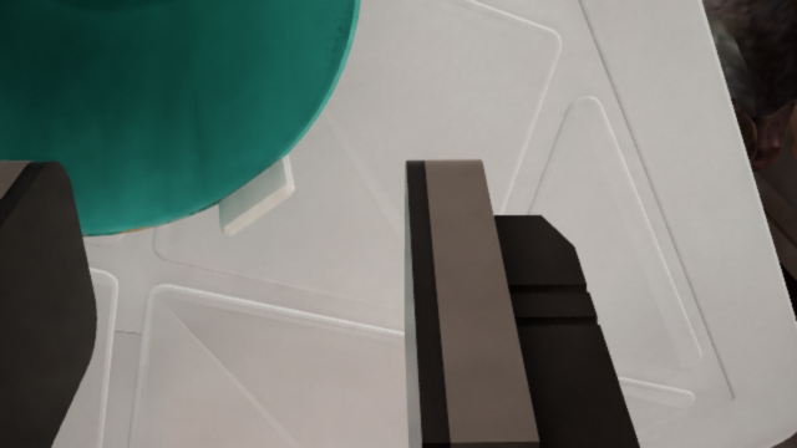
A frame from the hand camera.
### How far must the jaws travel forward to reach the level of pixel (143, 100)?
~9.9 cm

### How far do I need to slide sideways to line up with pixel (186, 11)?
3.2 cm left

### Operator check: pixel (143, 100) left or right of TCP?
left

